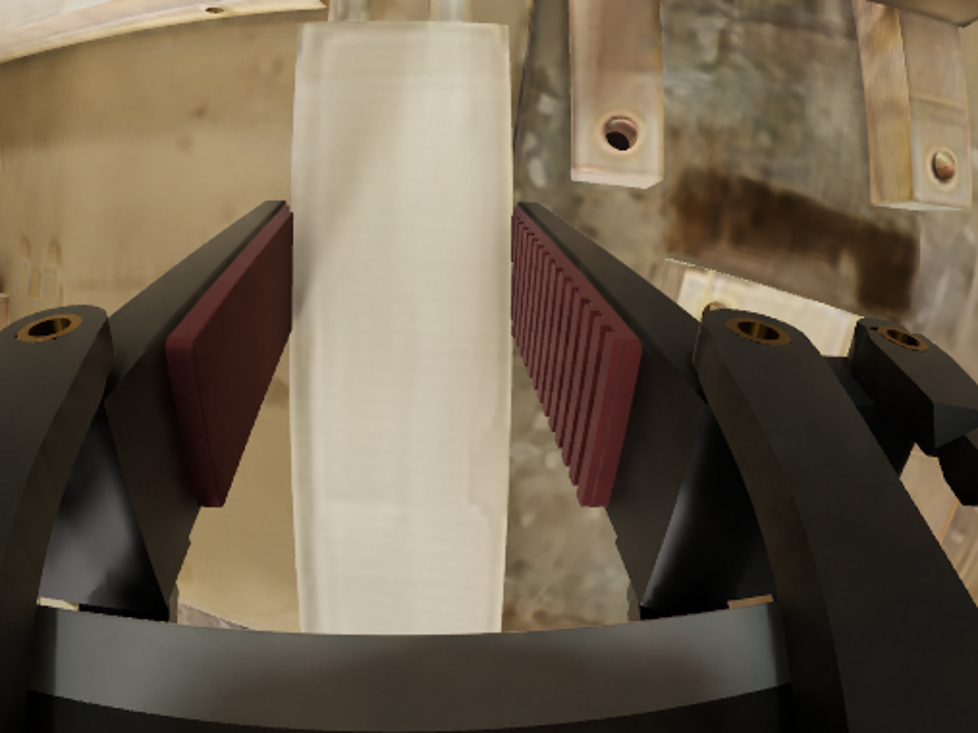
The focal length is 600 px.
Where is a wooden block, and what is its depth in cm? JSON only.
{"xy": [624, 97], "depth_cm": 14.5}
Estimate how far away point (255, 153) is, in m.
0.204
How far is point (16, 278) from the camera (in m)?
0.248
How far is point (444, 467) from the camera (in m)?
0.116
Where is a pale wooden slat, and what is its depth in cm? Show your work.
Location: (427, 415)
Endpoints: (293, 302), (510, 302)
Size in pixels = 510 - 293 = 217 px
Actual size ≈ 4.1 cm
Distance = focal length × actual size / size in pixels = 600 × 4.1 / 217 = 11.3 cm
